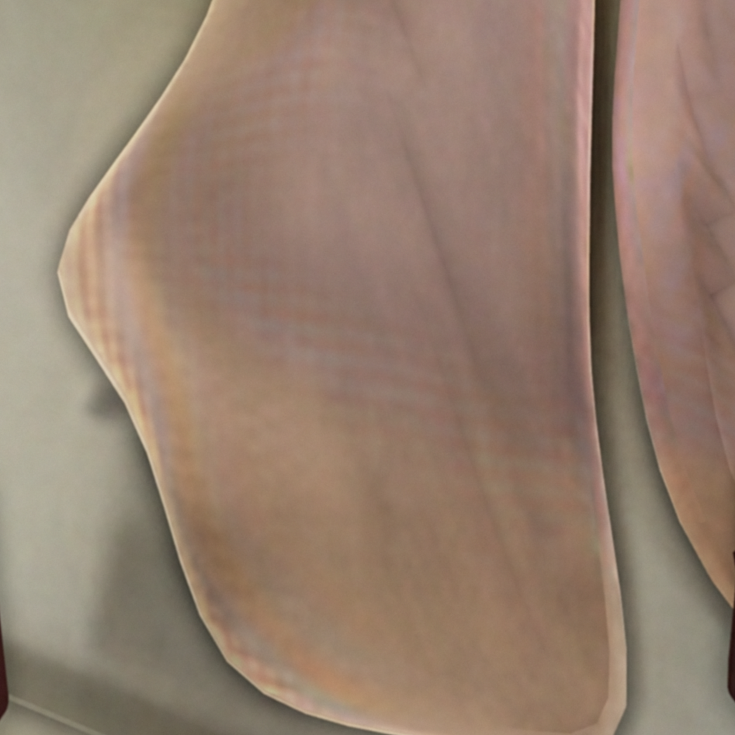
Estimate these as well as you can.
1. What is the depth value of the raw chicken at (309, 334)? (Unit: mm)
about 76 millimeters
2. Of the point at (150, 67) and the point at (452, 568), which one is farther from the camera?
the point at (150, 67)
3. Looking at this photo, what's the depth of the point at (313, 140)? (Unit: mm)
about 78 millimeters
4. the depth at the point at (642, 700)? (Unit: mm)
about 95 millimeters
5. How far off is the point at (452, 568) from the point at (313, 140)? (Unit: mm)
about 39 millimeters
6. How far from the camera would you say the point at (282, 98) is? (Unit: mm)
about 80 millimeters
